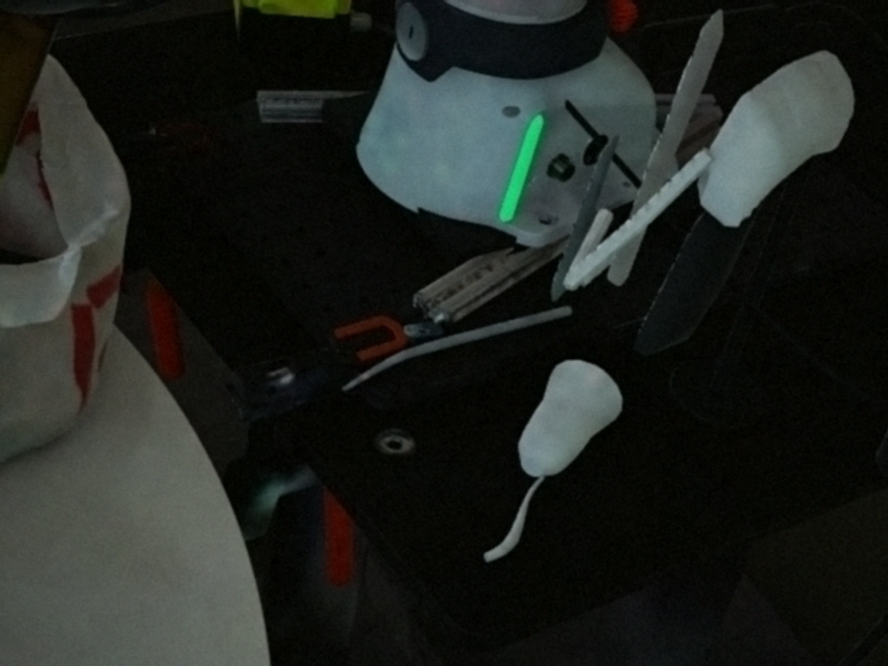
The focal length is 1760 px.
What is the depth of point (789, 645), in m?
1.833
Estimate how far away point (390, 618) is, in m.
1.836
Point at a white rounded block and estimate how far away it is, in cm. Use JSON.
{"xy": [757, 162], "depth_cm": 90.4}
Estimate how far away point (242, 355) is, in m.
1.053
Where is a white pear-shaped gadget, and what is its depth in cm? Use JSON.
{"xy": [545, 443], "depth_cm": 99.8}
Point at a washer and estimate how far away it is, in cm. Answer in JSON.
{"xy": [404, 439], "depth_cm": 102.3}
